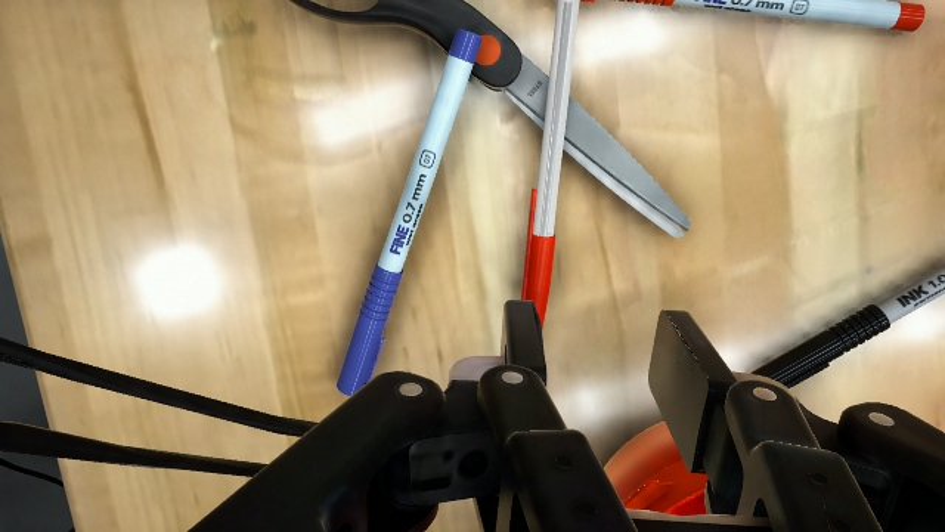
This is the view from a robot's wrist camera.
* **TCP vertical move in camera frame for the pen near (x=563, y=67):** up
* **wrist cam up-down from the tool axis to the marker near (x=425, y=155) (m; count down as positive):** -0.029
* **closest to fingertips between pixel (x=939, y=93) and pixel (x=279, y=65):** pixel (x=279, y=65)
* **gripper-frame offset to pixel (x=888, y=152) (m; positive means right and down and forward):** 0.127, -0.026, 0.101
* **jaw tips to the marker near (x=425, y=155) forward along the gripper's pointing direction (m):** 0.079
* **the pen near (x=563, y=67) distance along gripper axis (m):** 0.087
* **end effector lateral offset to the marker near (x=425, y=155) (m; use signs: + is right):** -0.047
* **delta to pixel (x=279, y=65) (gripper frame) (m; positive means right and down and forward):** -0.103, -0.057, 0.105
